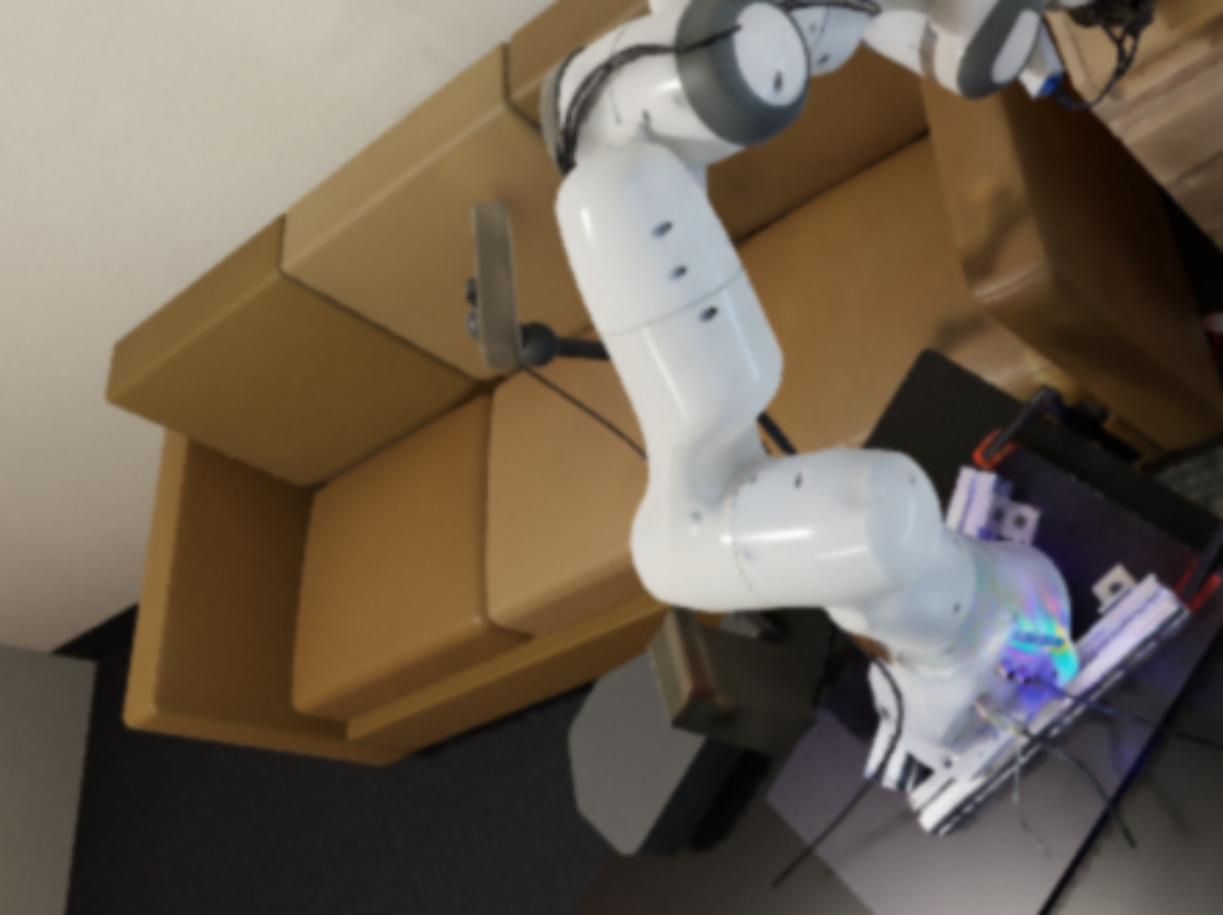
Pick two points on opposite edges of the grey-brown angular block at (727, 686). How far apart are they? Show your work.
Actual size: about 17.7 cm
Edge pixels: (652, 656), (817, 722)
Apparent size = sqrt((817 - 652)^2 + (722 - 656)^2) = 178 px
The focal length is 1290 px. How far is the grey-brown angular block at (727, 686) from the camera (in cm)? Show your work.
Depth = focal length * actual size / apparent size = 1290 * 17.7 / 178 = 128.3 cm
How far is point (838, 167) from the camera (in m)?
2.044
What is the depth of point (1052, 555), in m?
1.236
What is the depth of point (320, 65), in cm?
199.5
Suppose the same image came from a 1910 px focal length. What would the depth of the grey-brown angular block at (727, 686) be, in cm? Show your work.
Depth = focal length * actual size / apparent size = 1910 * 17.7 / 178 = 189.9 cm
